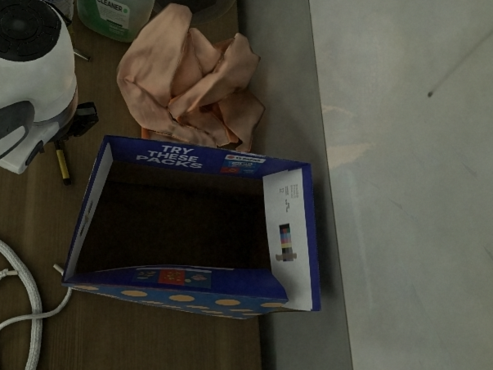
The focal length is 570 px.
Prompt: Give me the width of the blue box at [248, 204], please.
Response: approximately 26.1 cm

